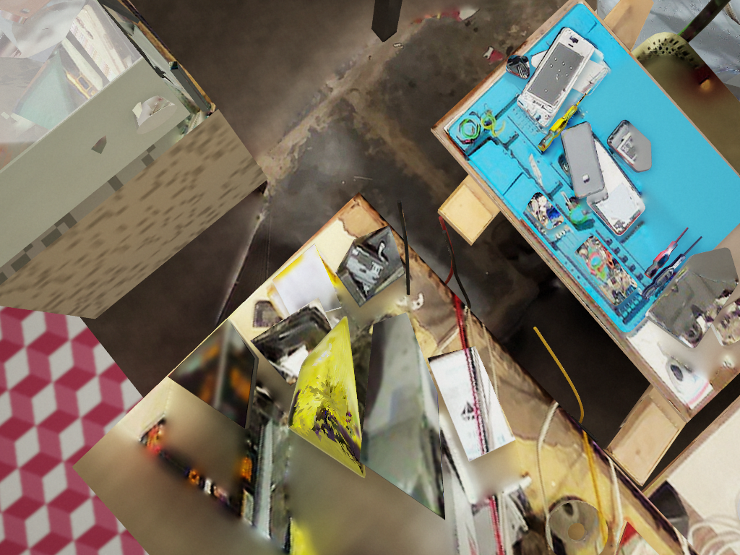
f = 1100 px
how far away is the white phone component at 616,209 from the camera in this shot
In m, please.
1.75 m
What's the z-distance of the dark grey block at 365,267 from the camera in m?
1.69 m
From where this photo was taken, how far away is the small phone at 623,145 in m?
1.75 m
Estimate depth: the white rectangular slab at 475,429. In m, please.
1.65 m
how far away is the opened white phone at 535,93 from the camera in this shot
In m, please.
1.76 m
